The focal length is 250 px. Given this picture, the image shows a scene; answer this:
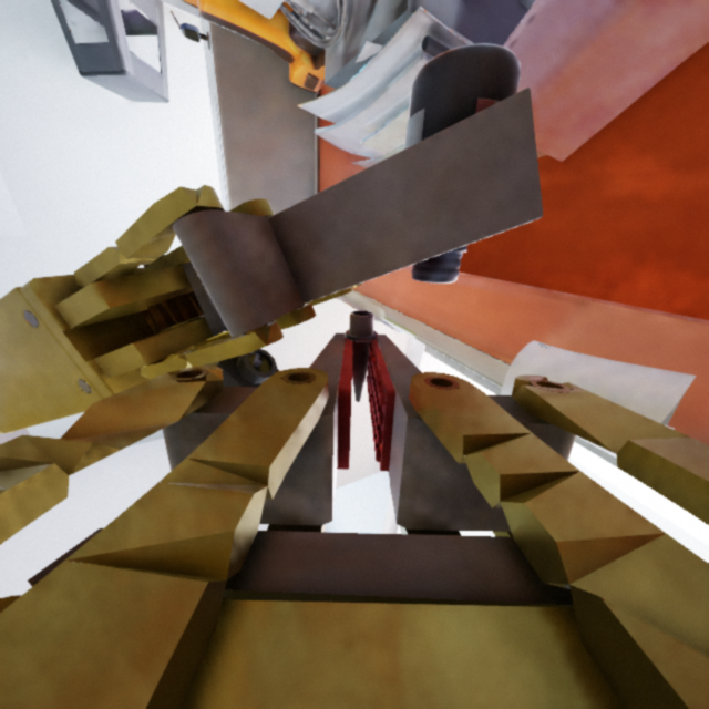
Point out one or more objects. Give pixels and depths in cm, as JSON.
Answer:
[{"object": "small black dropper nozzle", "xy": [361, 321], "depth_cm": 9.6}]

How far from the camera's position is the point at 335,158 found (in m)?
0.41

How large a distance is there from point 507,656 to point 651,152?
47.5 cm

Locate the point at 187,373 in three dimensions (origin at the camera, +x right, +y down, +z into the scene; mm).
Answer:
(-31, 4, 47)

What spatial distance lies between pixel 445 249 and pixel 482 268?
478 mm

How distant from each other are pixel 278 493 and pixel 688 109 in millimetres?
488

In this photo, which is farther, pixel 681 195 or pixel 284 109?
pixel 284 109

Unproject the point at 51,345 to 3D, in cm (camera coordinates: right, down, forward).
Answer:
(-9.1, -0.3, 7.5)

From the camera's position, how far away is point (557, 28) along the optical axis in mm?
180

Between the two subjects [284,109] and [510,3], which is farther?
[284,109]

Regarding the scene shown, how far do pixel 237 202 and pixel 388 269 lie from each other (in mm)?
450

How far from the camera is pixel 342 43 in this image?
251 mm

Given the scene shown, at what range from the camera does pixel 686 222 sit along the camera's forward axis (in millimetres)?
261

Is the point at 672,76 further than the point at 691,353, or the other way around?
the point at 672,76

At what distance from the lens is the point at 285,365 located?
561mm

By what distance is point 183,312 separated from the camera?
8.2 cm

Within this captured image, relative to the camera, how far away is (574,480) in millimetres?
23

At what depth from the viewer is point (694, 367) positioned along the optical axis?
0.10 m
